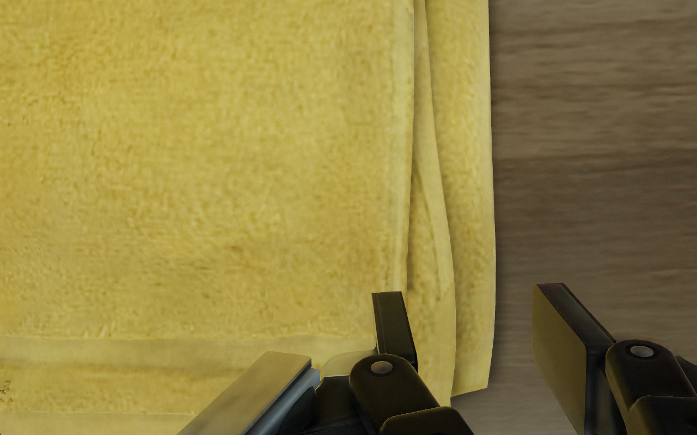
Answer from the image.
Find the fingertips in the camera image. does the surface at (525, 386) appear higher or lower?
lower
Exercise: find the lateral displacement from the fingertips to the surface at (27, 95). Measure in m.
left by 0.130
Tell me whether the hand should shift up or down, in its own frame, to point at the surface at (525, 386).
down
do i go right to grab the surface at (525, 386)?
yes
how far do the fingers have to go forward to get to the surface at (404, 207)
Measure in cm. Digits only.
5.1
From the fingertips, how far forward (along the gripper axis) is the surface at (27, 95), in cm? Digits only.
6.0
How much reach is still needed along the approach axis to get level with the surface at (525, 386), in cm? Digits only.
6.3
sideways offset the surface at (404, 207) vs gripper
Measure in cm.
left by 1.1
